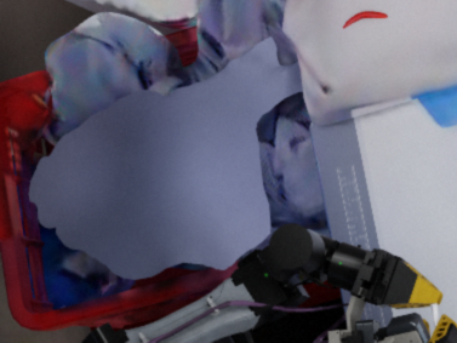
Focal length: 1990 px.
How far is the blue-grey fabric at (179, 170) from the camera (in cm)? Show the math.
Physical size ≈ 30.5 cm
Edge pixels: (147, 89), (220, 270)
Apparent size = √((220 - 147)² + (270 - 89)²) = 195 px
Distance = focal length × physical size / apparent size = 1990 × 30.5 / 195 = 311.3 cm
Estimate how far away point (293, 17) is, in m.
2.94
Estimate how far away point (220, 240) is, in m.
2.96
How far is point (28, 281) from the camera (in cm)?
309.5
